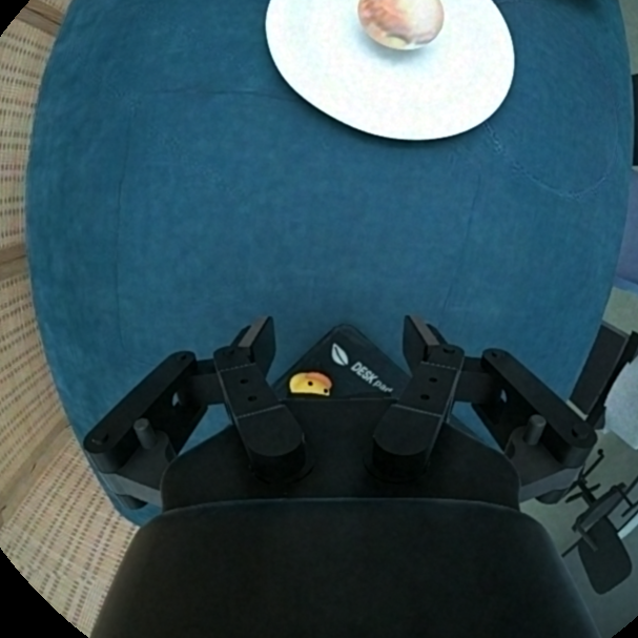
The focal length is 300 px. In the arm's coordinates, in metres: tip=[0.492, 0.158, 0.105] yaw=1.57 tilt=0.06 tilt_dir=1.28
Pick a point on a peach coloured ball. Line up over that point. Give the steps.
Peach coloured ball: pixel (396, 14)
Where the gripper would land: (331, 283)
Gap right in the image: about 0.039 m
Gap up in the image: about 0.199 m
Image right, in the arm's axes = (cos(yaw), sin(yaw)) = (cos(1.57), sin(1.57)) = (0.001, 1.000)
Image up, in the arm's axes = (-sin(yaw), cos(yaw)) = (-1.000, 0.001)
Move = gap right * image right + gap up * image up = 0.039 * (0.001, 1.000) + 0.199 * (-1.000, 0.001) = (-0.199, 0.039) m
New position = tip + move = (0.492, 0.158) + (-0.199, 0.039) = (0.293, 0.197) m
Length of the move = sqrt((-0.199)^2 + 0.039^2) = 0.203 m
Lined up already (within 0.02 m)? 0.203 >= 0.02, so no
